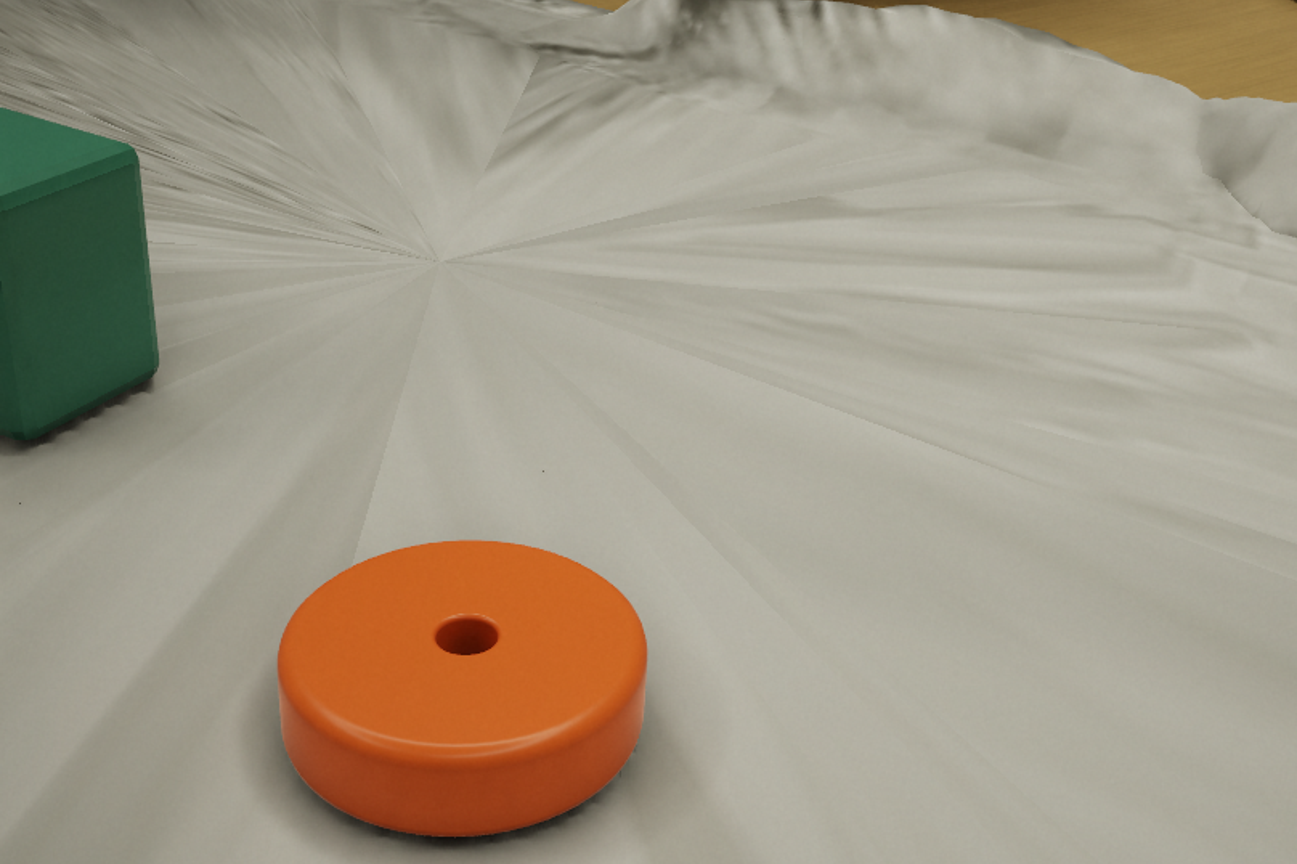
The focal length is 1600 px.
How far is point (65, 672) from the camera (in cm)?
16.5
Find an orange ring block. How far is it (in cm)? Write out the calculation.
Location: (426, 702)
Endpoints: (278, 688), (644, 688)
Apparent span = 644 − 278 = 366 px
True span ≈ 3.4 cm
Distance from the camera = focal length × true span / apparent span = 1600 × 3.4 / 366 = 14.9 cm
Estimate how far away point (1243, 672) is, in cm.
18.8
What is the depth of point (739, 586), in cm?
19.1
